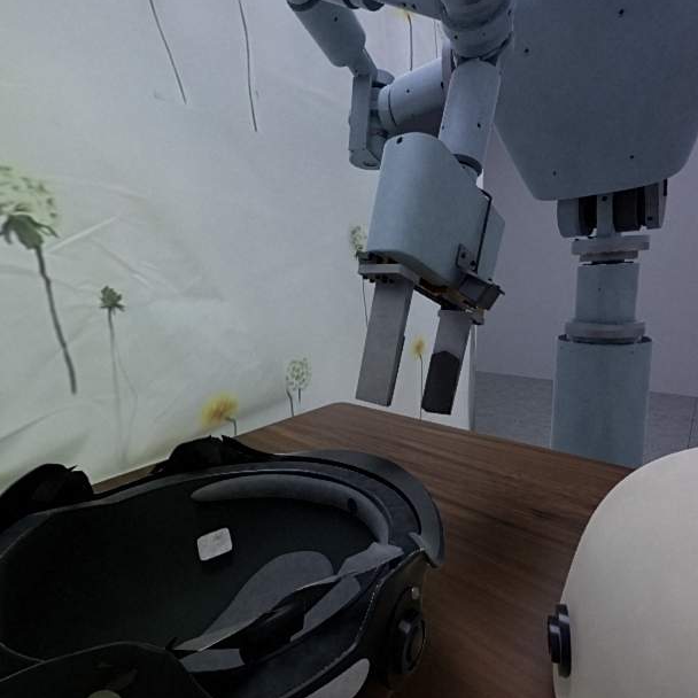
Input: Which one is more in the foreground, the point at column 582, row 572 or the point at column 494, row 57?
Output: the point at column 582, row 572
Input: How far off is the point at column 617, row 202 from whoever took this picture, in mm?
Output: 653 mm
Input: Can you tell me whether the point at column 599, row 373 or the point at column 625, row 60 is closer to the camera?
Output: the point at column 625, row 60
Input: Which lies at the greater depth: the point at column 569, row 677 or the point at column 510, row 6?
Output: the point at column 510, row 6
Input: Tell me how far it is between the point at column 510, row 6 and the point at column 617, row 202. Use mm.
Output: 488 mm
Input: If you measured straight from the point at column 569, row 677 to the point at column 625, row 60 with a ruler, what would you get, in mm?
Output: 615 mm
